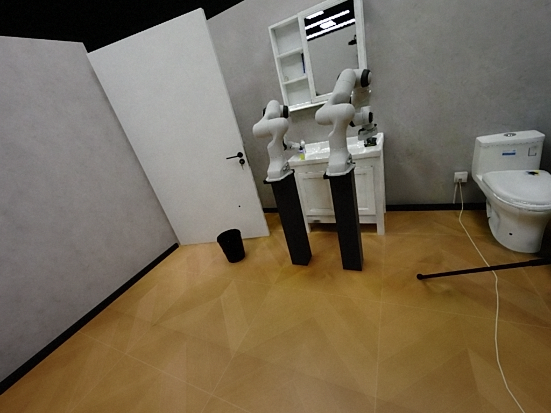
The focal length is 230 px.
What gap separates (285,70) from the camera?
7.272 ft

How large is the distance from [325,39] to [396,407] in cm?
241.2

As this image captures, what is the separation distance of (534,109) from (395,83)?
97.1 centimetres

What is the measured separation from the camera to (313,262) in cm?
202.1

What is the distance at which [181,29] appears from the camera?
6.008ft

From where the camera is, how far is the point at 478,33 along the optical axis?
1.62 metres

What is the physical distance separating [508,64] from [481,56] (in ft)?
0.60

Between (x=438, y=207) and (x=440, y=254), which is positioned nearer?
(x=440, y=254)

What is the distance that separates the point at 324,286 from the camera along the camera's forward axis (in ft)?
5.72

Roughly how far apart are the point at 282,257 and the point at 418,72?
1.91 m

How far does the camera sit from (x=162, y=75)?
2009mm

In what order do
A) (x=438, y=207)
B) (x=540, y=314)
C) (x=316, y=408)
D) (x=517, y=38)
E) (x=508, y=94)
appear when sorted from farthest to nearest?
(x=438, y=207)
(x=508, y=94)
(x=517, y=38)
(x=540, y=314)
(x=316, y=408)

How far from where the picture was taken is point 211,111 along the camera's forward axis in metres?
2.08

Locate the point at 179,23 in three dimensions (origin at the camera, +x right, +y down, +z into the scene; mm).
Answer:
(-751, -1429, 1817)

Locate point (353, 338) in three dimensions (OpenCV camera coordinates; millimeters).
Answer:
(452, 763, 1342)

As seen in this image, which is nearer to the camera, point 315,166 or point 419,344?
point 419,344

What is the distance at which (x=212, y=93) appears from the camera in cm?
200.7
